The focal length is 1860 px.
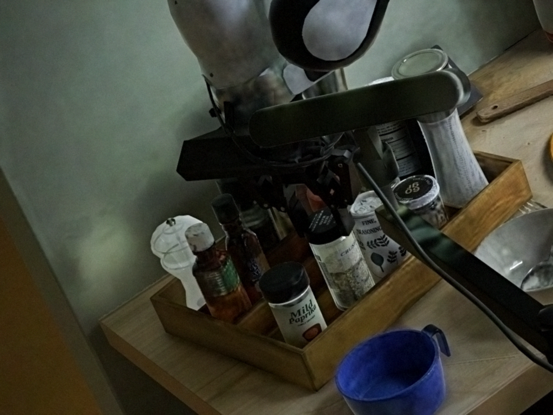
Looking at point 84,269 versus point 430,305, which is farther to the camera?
point 84,269

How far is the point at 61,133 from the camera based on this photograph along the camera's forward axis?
2.118 m

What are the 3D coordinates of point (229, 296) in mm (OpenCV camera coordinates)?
(-51, 97, 2010)

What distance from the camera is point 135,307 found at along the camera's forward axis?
2.200 metres

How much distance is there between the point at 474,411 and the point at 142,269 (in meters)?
0.553

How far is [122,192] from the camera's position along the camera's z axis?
2.182 metres

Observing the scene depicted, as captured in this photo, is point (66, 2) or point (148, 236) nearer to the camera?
point (66, 2)

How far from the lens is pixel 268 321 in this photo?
2.044 metres

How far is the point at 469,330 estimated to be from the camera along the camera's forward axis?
1931 millimetres

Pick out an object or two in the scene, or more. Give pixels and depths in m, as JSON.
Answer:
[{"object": "blue bowl", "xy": [385, 365], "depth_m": 1.905}, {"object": "long wooden utensil", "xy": [494, 113], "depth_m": 2.263}, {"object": "sauce bottle", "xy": [225, 276], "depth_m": 1.999}]

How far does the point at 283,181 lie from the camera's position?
1.897 meters

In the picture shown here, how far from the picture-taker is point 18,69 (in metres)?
2.067

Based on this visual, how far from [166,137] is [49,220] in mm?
171

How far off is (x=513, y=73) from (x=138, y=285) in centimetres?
54.8

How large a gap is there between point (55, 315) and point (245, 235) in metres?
0.368

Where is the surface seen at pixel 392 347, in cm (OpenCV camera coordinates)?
(11.9, 14.3, 189.8)

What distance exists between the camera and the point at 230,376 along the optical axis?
2013 mm

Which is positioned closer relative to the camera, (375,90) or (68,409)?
(375,90)
